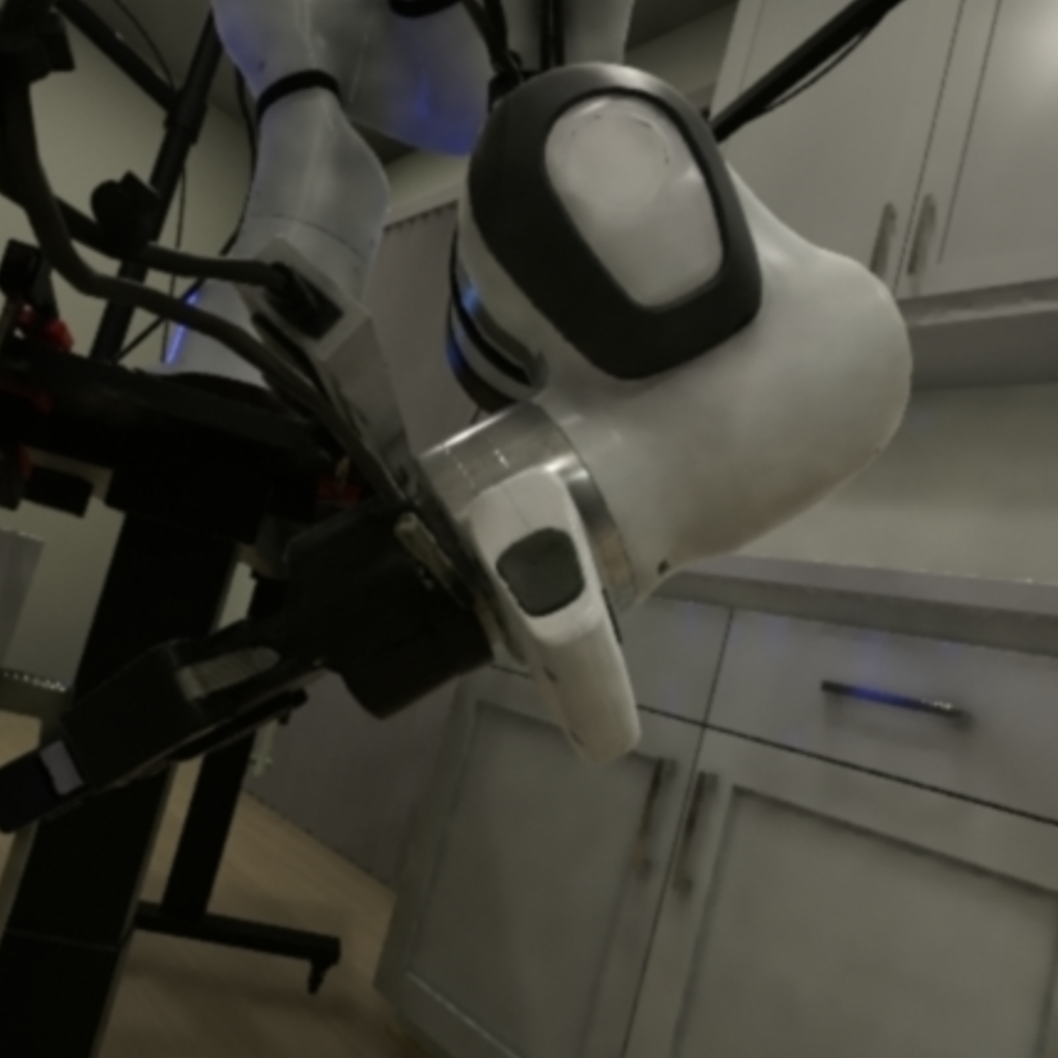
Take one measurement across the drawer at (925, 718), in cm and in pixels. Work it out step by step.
Actual span ≈ 16.2 cm
Endpoints: (910, 781), (945, 641)
Apparent span = √((945 - 910)² + (781 - 641)²) = 144 px
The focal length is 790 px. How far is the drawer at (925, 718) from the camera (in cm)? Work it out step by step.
Depth = focal length × actual span / apparent span = 790 × 16.2 / 144 = 88.9 cm
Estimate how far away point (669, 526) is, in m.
0.266
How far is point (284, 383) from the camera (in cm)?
18.3
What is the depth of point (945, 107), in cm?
138.6
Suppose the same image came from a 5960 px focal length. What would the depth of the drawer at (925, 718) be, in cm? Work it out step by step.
Depth = focal length × actual span / apparent span = 5960 × 16.2 / 144 = 670.5 cm
